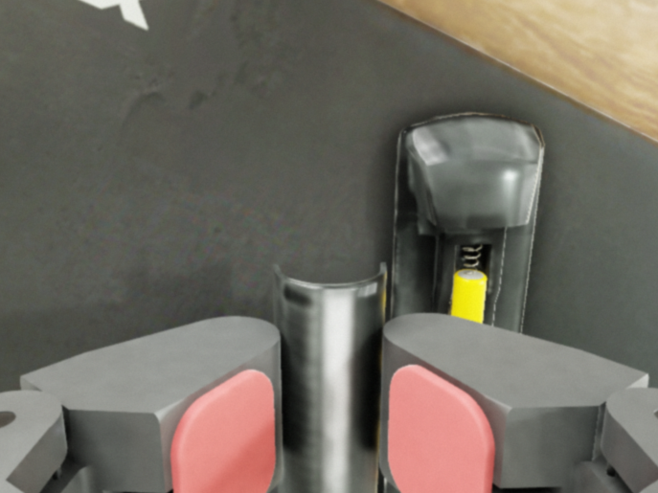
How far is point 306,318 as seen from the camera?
0.138 m

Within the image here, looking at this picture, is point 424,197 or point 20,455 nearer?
point 20,455

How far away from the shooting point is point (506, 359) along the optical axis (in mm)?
128

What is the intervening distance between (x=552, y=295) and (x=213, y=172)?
0.131 metres

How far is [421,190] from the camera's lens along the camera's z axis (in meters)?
0.186

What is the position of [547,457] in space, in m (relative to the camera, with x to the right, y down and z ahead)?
(0.042, 0.040, 0.112)

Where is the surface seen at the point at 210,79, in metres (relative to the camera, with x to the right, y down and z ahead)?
(-0.037, -0.053, 0.180)

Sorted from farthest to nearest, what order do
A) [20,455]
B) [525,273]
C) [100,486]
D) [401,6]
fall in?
[525,273], [401,6], [100,486], [20,455]

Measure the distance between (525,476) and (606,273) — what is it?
0.126 metres

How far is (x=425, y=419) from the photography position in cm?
12.6

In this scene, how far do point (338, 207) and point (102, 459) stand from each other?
11.4 centimetres

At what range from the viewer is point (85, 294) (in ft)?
0.659

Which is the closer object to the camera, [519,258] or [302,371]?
[302,371]

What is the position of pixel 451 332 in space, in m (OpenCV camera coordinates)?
(0.030, 0.021, 0.142)

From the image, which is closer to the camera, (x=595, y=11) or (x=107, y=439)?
(x=107, y=439)

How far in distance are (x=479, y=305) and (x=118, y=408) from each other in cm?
12.4

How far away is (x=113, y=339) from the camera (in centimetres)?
20.8

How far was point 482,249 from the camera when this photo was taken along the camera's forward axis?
195 millimetres

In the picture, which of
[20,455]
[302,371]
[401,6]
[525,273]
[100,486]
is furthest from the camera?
[525,273]

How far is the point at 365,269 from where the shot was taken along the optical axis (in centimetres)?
20.7

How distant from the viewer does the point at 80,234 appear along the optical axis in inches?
7.61

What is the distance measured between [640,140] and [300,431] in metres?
0.149

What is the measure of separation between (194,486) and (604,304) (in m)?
0.170
